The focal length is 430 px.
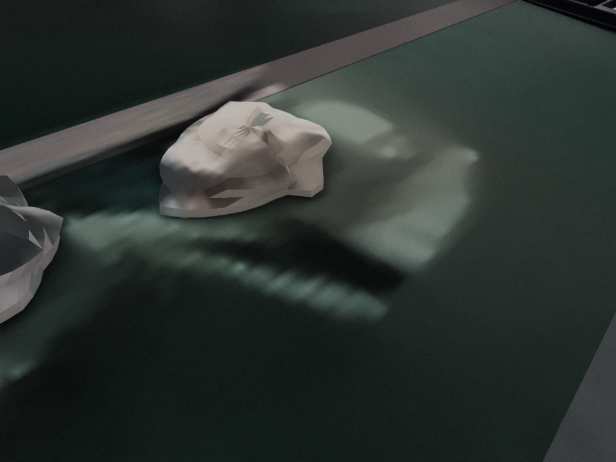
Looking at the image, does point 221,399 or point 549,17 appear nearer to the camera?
point 221,399

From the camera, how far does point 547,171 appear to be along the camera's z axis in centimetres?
33.5

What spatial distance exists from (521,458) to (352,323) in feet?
0.296

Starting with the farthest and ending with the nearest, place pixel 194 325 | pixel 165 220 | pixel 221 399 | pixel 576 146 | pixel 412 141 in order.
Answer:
pixel 576 146
pixel 412 141
pixel 165 220
pixel 194 325
pixel 221 399

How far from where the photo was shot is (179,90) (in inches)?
14.36

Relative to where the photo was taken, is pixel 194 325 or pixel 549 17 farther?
pixel 549 17

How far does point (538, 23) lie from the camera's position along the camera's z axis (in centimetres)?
59.1

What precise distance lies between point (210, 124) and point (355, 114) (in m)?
0.130

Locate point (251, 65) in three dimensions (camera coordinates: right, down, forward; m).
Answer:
(-0.054, -0.158, 0.412)

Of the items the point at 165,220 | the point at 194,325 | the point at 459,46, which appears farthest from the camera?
the point at 459,46

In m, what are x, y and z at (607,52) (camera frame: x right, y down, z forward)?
(0.373, -0.223, 0.540)

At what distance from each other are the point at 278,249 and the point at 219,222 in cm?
4.0

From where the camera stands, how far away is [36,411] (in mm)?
173

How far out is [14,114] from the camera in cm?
31.7

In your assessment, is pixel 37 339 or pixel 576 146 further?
pixel 576 146

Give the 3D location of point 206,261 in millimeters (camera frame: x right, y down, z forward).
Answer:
(-55, 17, 236)

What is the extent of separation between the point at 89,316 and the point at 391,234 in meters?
0.171

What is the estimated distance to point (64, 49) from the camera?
400mm

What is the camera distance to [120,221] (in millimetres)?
250

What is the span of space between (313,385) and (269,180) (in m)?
0.125

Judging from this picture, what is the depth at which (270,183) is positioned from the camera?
10.36 inches

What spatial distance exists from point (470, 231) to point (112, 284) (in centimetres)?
21.2

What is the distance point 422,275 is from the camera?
24.6 centimetres
